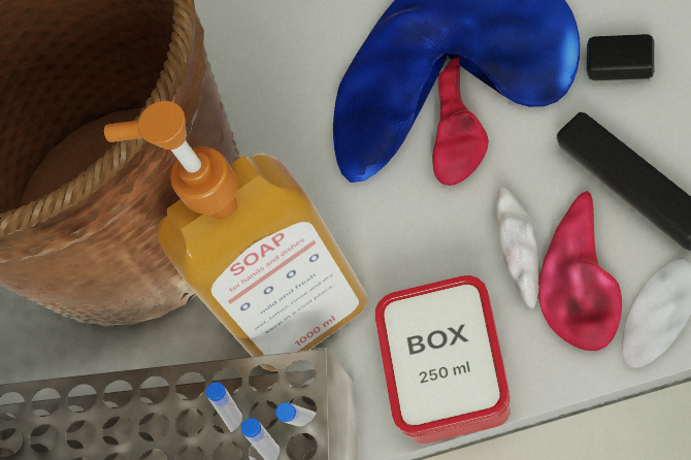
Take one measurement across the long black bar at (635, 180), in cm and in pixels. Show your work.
Real size ~ 3.3 cm
Endpoints: (621, 198), (649, 164)
Size in pixels = sqrt((649 - 621)**2 + (198 - 164)**2) = 44 px
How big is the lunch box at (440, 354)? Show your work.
Real size ~ 11.2 cm
Endpoints: (426, 284), (457, 436)
Size in pixels = sqrt((457 - 426)**2 + (436 - 284)**2) = 155 px
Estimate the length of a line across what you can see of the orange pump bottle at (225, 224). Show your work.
Real size ~ 9.4 cm
Endpoints: (171, 261), (294, 179)
Size in pixels = sqrt((294 - 171)**2 + (261 - 179)**2) = 148 px
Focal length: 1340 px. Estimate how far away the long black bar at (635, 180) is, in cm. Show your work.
Depth = focal length * real size / size in pixels = 1340 * 3.3 / 44 = 100.5 cm
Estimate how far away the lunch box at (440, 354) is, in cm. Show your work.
Depth = focal length * real size / size in pixels = 1340 * 11.2 / 155 = 96.8 cm
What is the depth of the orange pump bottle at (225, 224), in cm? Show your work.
Depth = focal length * real size / size in pixels = 1340 * 9.4 / 148 = 85.1 cm
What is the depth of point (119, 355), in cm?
102.2
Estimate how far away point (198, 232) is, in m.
0.83
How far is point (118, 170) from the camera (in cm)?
81.5
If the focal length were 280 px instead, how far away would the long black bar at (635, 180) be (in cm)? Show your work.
Depth = focal length * real size / size in pixels = 280 * 3.3 / 44 = 21.0 cm
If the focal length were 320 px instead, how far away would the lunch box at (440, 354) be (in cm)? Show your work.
Depth = focal length * real size / size in pixels = 320 * 11.2 / 155 = 23.1 cm
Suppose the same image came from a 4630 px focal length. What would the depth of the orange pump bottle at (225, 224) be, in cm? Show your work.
Depth = focal length * real size / size in pixels = 4630 * 9.4 / 148 = 294.1 cm
